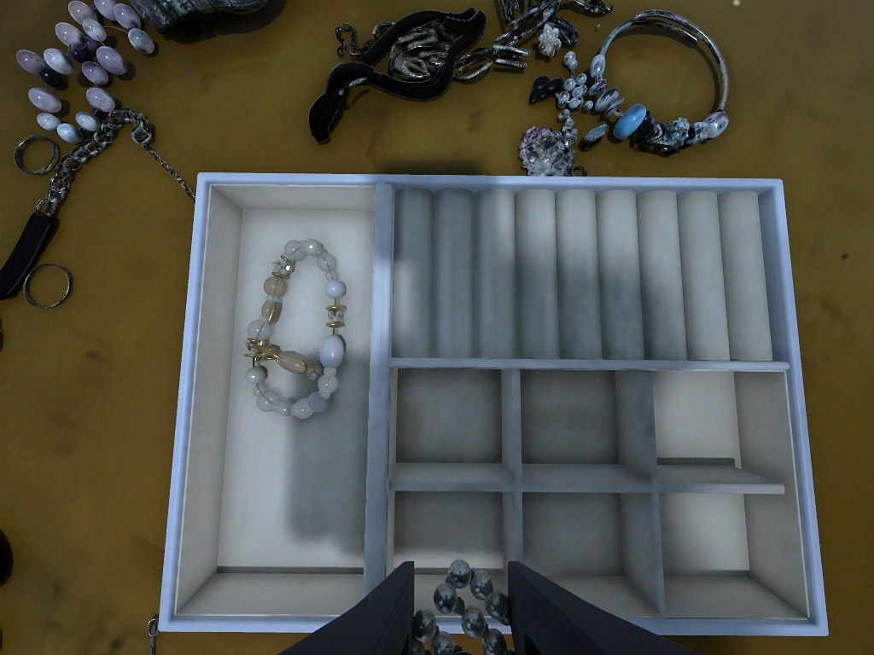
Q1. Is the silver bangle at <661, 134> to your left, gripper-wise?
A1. No.

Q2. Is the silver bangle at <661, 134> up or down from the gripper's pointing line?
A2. up

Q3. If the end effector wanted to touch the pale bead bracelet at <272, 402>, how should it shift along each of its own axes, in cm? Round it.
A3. left by 7 / up by 4 / forward by 3

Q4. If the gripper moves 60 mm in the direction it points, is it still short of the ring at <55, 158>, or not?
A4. No.

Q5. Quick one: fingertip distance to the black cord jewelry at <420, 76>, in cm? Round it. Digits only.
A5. 19

